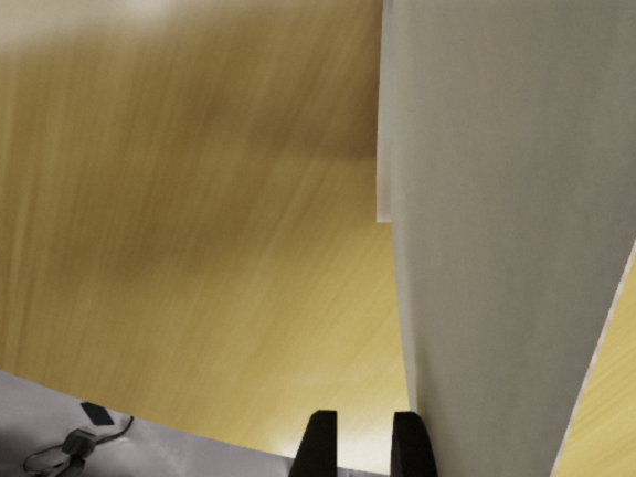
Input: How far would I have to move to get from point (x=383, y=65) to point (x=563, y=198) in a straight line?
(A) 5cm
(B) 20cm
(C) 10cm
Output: C
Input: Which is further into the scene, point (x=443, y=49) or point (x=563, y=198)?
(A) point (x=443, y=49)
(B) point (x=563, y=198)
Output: A
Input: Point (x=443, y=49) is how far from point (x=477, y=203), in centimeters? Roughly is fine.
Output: 2cm
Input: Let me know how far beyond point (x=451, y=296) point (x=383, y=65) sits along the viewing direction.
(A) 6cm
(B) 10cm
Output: A
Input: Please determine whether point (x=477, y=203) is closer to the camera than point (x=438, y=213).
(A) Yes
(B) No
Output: A
